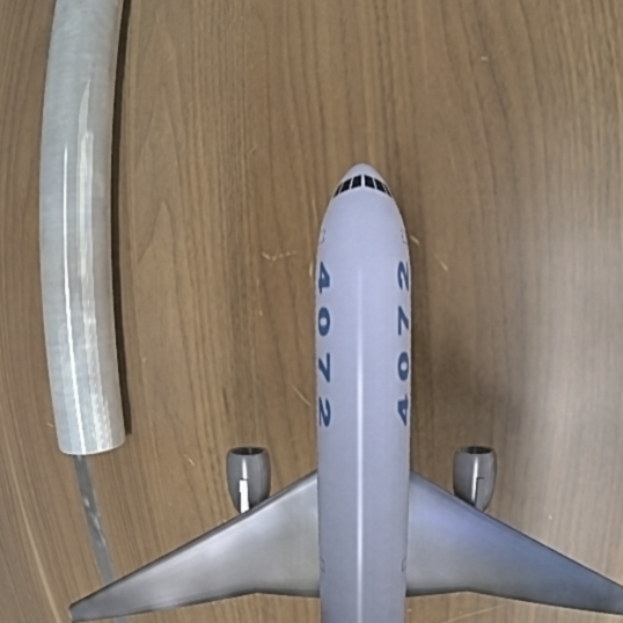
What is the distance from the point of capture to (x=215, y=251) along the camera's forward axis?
278mm

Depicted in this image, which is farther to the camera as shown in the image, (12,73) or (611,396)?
(12,73)

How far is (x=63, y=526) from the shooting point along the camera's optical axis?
1.182 ft

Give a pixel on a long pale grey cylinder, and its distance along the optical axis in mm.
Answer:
(118,294), 308 mm

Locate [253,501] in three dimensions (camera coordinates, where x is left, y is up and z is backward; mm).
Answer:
(12, -36, -95)

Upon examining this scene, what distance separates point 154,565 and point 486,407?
0.18m

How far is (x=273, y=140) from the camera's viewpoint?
259 mm

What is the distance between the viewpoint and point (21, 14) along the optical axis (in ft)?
1.11

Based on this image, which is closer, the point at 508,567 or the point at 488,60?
the point at 508,567

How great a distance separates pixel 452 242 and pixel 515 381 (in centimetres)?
6.9

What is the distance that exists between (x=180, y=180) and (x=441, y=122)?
0.14 metres

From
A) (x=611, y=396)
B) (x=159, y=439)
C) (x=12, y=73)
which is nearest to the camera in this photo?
(x=611, y=396)

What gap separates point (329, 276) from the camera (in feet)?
0.28

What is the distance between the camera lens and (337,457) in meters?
0.08

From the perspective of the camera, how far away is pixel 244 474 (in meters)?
0.09

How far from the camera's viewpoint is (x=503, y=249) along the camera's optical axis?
220 mm

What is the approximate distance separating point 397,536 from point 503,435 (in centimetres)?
16.2

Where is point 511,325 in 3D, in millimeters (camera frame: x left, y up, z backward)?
(-89, -5, -220)
